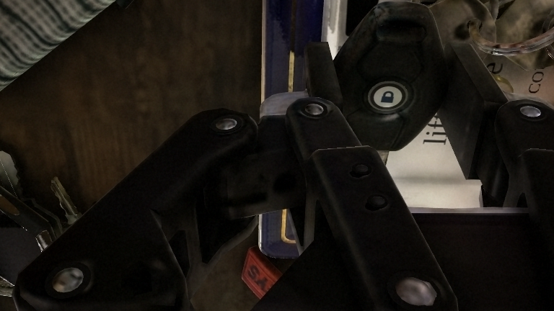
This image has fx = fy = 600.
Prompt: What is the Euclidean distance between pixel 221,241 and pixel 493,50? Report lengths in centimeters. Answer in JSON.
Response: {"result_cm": 10.5}

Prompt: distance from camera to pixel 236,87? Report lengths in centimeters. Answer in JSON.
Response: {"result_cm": 22.0}

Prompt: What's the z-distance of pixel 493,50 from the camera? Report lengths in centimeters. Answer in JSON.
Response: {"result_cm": 17.8}

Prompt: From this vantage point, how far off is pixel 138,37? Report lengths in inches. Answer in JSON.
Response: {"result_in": 8.2}

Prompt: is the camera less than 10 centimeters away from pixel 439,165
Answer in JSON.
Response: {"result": false}

